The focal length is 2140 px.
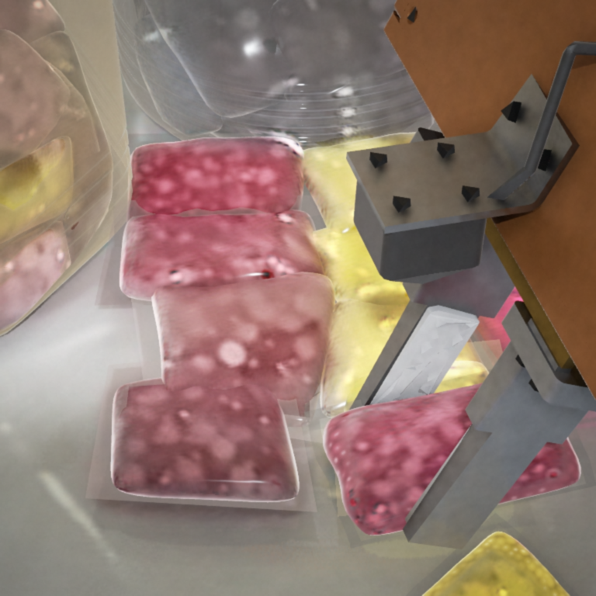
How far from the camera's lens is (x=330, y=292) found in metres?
0.648

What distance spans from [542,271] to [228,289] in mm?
198

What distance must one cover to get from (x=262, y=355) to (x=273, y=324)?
11mm

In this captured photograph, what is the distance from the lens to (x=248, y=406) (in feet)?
2.037

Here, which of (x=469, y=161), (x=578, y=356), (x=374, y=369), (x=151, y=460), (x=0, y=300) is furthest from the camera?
(x=0, y=300)

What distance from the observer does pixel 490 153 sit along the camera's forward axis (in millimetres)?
480

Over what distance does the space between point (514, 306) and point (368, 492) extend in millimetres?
73

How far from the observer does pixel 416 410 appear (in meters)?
0.535

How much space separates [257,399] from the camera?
2.046 ft

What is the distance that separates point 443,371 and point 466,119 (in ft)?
0.238

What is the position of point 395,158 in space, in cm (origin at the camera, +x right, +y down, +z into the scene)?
(2.2, -3.1, 47.7)

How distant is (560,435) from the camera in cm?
50.1

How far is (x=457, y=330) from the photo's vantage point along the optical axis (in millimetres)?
532

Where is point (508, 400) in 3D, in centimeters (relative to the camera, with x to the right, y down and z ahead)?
(4.8, 2.3, 48.6)

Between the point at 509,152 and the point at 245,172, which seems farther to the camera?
the point at 245,172

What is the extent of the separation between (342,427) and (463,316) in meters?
0.041

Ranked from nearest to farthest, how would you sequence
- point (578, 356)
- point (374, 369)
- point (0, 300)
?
point (578, 356) < point (374, 369) < point (0, 300)

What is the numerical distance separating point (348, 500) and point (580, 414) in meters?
0.064

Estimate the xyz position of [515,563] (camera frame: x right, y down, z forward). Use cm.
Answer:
(5.8, 7.1, 57.2)

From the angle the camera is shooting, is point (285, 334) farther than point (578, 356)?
Yes

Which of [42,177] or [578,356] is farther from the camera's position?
[42,177]

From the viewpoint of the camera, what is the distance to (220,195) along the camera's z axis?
69.0 cm

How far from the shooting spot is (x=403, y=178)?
0.472 meters
